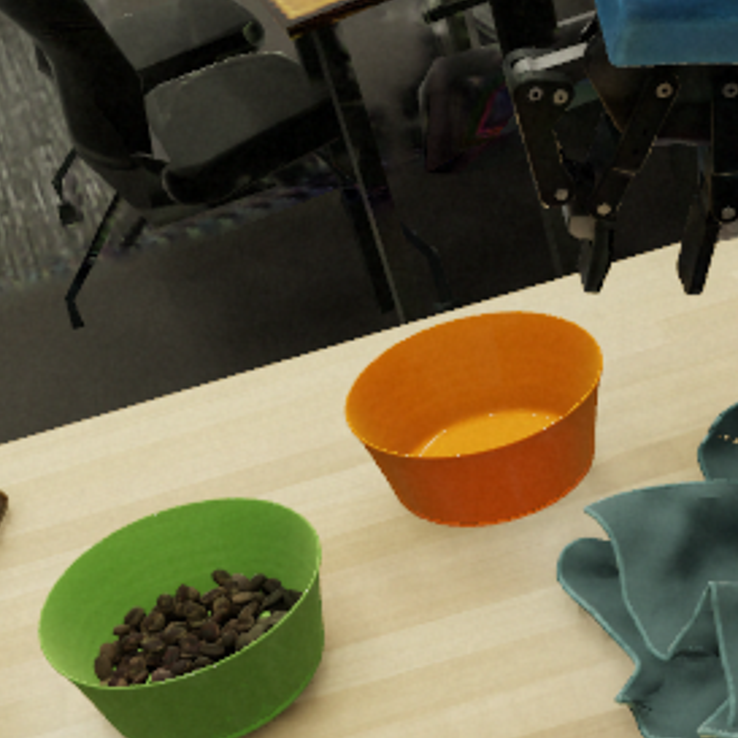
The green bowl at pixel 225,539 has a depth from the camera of 68.0 cm.
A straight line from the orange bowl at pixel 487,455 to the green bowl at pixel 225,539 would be 12.2 cm long.
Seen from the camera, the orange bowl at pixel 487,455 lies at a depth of 65.6 cm.
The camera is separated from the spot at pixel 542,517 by 68.8 cm.
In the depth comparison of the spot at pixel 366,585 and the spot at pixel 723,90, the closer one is the spot at pixel 723,90.
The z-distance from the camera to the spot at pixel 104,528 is 77.3 cm.
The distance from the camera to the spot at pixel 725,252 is 84.7 cm.
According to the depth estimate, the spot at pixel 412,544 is 69.5 cm from the camera.
